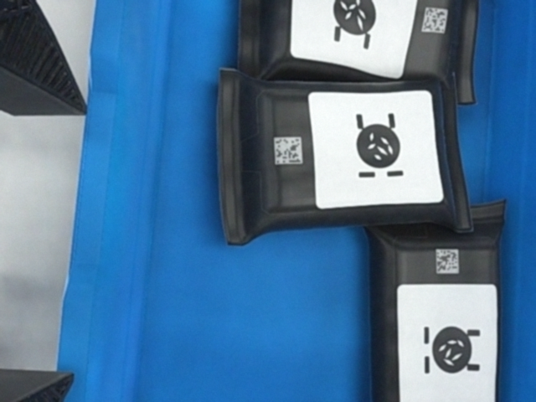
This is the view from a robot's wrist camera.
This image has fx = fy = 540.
move to the spot at <152, 216> in tool frame = 1 cm right / 1 cm up / 8 cm forward
the spot at <460, 38> sideways distance from gripper = 17 cm right
the black packet at <354, 151> from gripper fingertips = 13 cm
finger-to-spot at <404, 196> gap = 15 cm
the spot at <460, 38> depth along approach from the gripper tips = 11 cm
vertical aim offset for the spot at <460, 38>, gripper frame = 11 cm up
